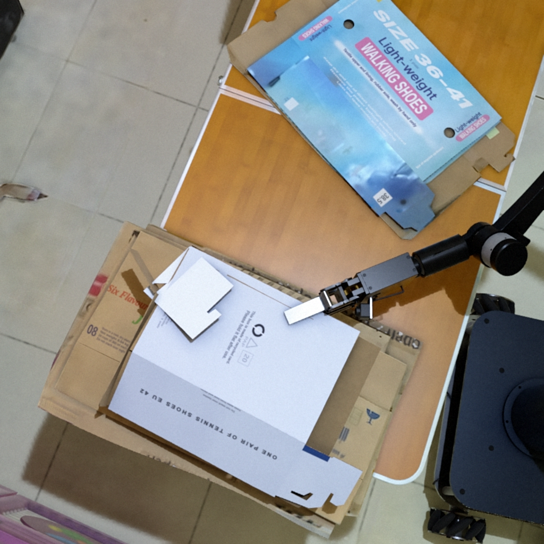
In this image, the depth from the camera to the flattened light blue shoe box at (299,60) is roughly 1.57 m.
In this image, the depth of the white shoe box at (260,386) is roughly 1.26 m.
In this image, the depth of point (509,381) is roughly 1.90 m.
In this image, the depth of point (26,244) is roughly 2.17 m.
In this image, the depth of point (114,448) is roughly 2.06 m.
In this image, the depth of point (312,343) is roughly 1.28 m.
